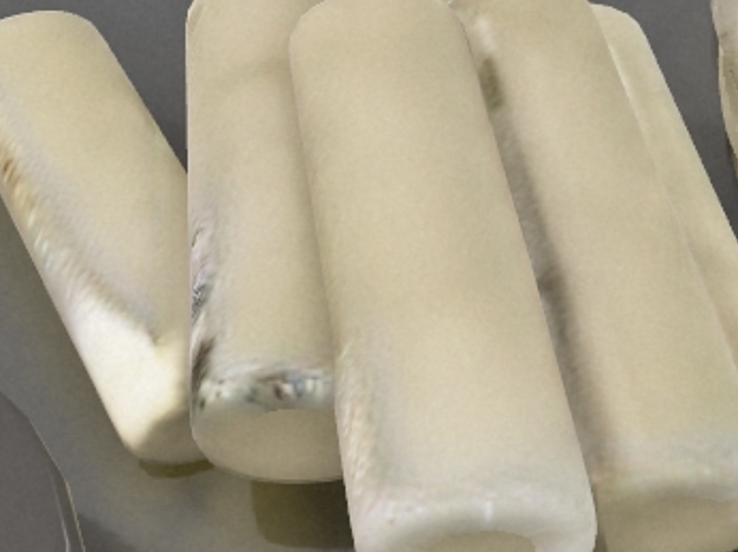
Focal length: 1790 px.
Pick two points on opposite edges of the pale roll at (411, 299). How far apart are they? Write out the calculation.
Actual span ≈ 2.0 cm
Opposite edges: (330, 314), (534, 277)
Span in the image = √((534 − 330)² + (314 − 277)²) = 207 px
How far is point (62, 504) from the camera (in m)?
0.139
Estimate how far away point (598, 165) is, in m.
0.188
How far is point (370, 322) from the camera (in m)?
0.166
